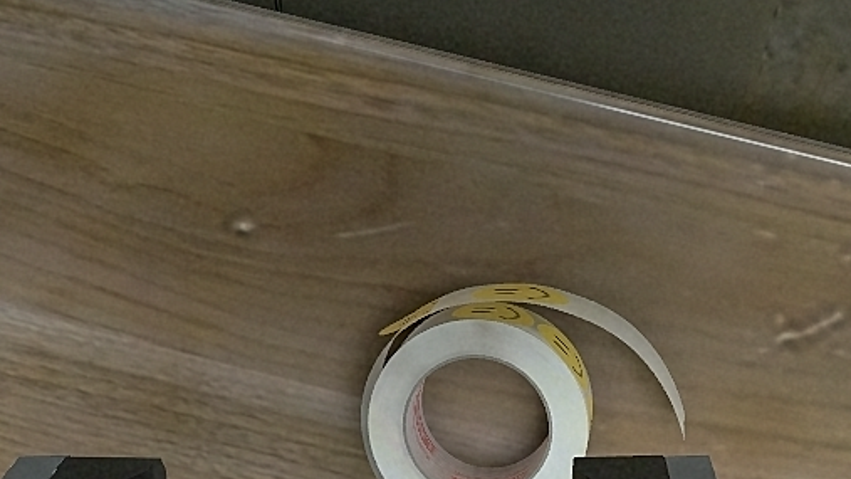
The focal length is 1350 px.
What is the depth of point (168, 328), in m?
0.427
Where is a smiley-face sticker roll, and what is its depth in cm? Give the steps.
Location: (423, 464)
Opposite edges: (372, 471), (634, 327)
Size in the image = √((634 − 372)² + (471 − 327)²) = 299 px
Real size ≈ 8.9 cm
Depth = focal length × real size / size in the image = 1350 × 8.9 / 299 = 40.2 cm
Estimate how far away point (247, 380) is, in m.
0.428
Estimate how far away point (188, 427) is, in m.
0.433
